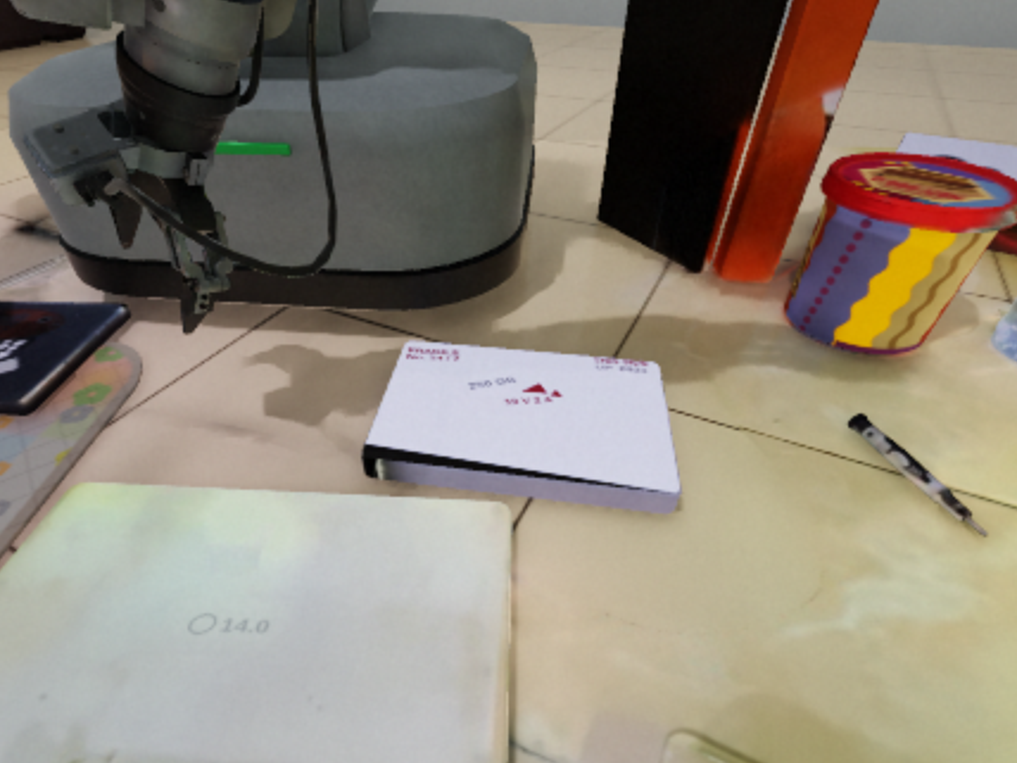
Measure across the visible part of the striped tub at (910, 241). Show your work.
Real size ≈ 22.3 cm
Opposite edges: (877, 353), (936, 157)
Apparent size = √((936 − 877)² + (353 − 157)²) = 205 px
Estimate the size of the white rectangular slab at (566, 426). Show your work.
Real size ≈ 26.5 cm
Opposite edges: (380, 405), (672, 439)
Apparent size = √((672 − 380)² + (439 − 405)²) = 294 px
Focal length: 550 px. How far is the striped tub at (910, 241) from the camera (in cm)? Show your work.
Depth = focal length × real size / apparent size = 550 × 22.3 / 205 = 59.8 cm
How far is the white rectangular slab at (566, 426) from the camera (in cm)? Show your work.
Depth = focal length × real size / apparent size = 550 × 26.5 / 294 = 49.6 cm
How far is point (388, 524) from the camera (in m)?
0.425
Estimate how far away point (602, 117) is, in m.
1.378
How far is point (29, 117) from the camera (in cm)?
54.3
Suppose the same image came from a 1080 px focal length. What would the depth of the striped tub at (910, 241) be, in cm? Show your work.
Depth = focal length × real size / apparent size = 1080 × 22.3 / 205 = 117.5 cm
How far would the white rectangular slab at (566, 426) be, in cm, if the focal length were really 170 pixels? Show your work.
Depth = focal length × real size / apparent size = 170 × 26.5 / 294 = 15.3 cm
